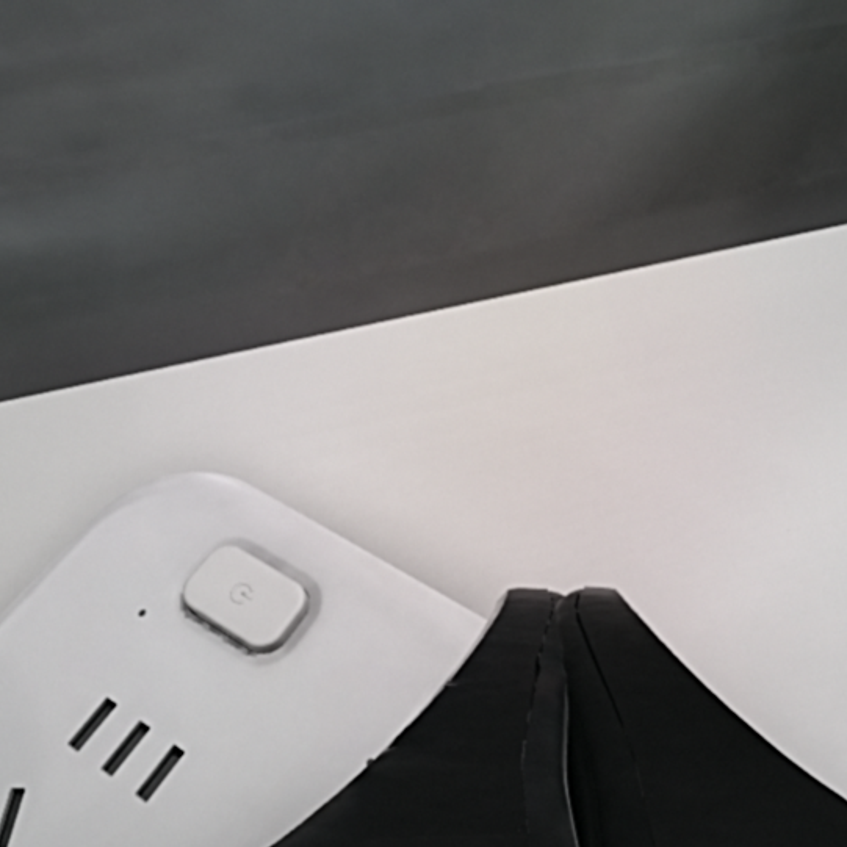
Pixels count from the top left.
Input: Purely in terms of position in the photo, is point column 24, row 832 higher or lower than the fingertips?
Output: lower
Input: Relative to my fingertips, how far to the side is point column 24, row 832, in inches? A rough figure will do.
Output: 3 inches to the left
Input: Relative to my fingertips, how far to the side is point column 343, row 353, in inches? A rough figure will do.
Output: 2 inches to the left
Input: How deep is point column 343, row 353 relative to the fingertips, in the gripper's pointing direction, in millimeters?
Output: 114 millimeters
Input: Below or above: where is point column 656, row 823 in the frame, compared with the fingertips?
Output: below
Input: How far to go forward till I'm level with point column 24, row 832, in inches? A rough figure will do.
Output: 1 inch
